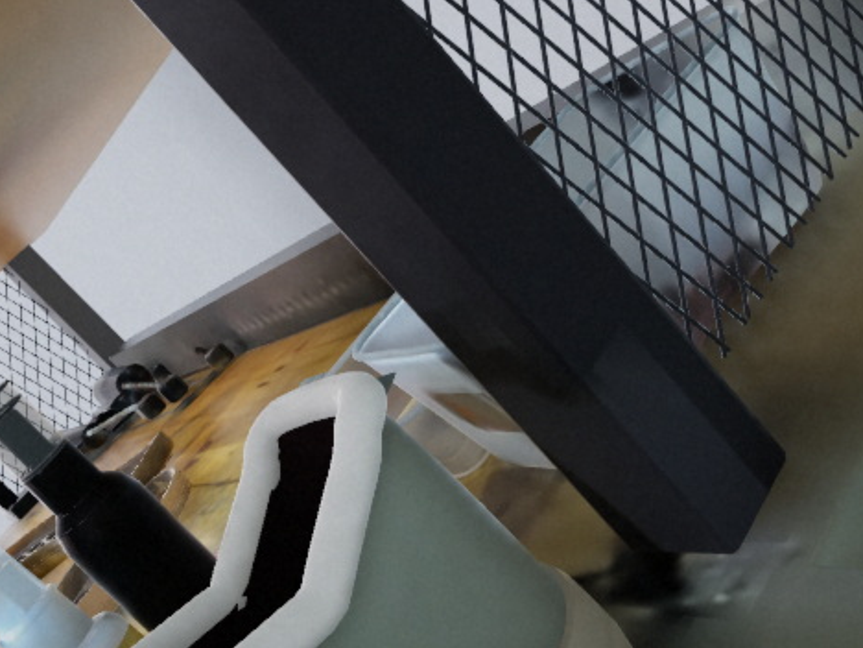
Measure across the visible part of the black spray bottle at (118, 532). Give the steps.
True span ≈ 3.7 cm
Edge pixels: (81, 570), (154, 496)
Apparent span = √((154 − 81)² + (570 − 496)²) = 104 px
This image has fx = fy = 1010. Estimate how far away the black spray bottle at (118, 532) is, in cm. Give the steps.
Depth = focal length × true span ÷ apparent span = 1010 × 3.7 ÷ 104 = 35.9 cm
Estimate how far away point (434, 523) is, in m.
0.229
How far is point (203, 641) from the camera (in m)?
0.246
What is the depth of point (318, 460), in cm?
27.0
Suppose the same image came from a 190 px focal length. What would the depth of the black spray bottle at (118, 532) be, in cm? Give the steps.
Depth = focal length × true span ÷ apparent span = 190 × 3.7 ÷ 104 = 6.8 cm
